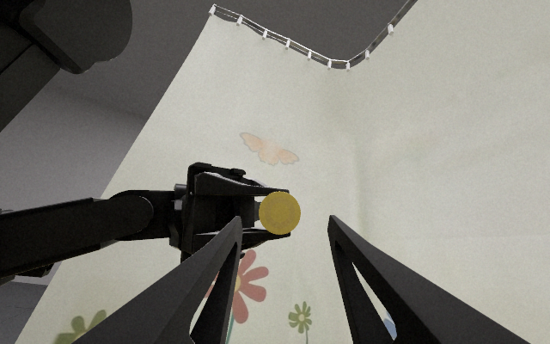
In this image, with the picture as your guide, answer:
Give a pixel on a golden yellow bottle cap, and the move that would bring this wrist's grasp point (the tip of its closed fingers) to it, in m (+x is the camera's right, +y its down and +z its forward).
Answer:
(279, 205), offset (-0.003, -0.009, 0.009)

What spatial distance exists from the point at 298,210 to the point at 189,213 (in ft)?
0.354

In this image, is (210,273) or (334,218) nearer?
(210,273)

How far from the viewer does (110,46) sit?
24.8cm

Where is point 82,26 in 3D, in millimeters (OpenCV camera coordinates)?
(-231, -174, 206)

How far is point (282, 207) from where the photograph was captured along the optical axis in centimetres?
11.9

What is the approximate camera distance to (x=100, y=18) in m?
0.221

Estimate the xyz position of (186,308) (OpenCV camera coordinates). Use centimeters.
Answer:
(-2.5, 3.9, 4.9)

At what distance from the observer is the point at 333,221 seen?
9.9 centimetres

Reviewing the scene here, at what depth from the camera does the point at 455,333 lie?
38mm

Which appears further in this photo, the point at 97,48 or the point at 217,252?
the point at 97,48

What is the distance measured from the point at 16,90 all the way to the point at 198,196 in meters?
0.243

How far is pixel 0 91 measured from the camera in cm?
17.6

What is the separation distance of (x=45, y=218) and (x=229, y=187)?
0.187 meters

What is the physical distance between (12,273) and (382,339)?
29.2cm

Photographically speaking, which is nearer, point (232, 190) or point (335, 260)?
point (335, 260)

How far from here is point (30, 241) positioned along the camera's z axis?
15.7cm

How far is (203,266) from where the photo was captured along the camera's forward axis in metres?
0.062
